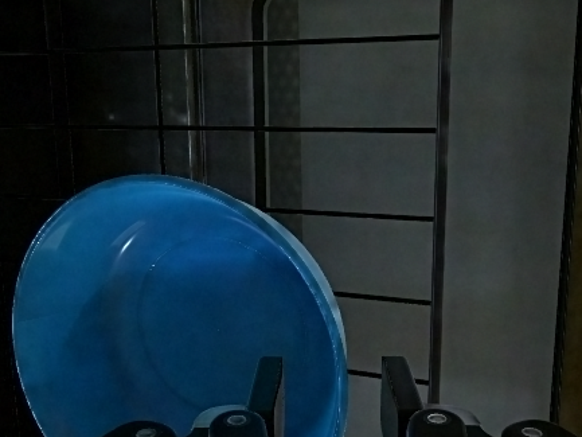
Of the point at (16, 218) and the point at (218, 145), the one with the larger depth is the point at (16, 218).
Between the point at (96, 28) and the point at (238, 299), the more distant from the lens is the point at (96, 28).
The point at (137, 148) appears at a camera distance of 12.8 inches.
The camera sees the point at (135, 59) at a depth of 12.5 inches.
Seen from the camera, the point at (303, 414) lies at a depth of 8.5 inches.
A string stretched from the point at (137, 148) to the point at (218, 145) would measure 1.9 inches.
